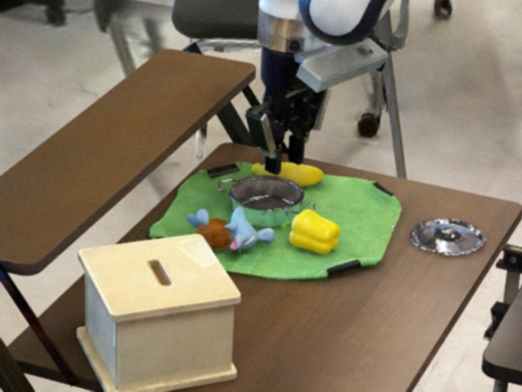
Can you estimate how wide the yellow bell pepper @ (309, 231) actually is? -> Approximately 0.05m.
The yellow bell pepper @ (309, 231), length end to end? -> 0.07m.
Compare the depth of the pot @ (271, 196) and the wooden box @ (161, 295). Which is farther? -> My answer is the pot.
distance the yellow bell pepper @ (309, 231) and the plush toy @ (242, 232) -> That's roughly 0.09m.
